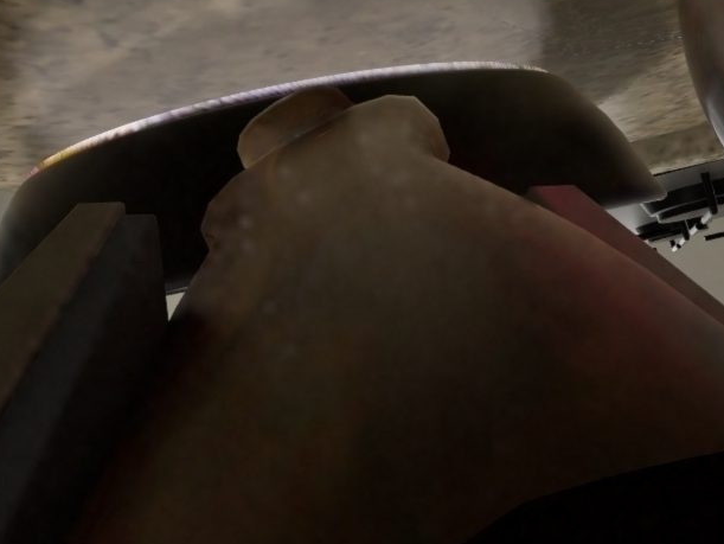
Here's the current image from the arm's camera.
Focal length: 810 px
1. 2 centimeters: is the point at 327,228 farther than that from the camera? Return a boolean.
True
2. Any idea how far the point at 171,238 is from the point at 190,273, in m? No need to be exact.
Roughly 0.01 meters
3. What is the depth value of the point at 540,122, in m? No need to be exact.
Roughly 0.21 meters
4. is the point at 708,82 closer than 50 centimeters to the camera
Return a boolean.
True
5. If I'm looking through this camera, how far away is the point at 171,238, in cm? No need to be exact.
Roughly 18 centimeters
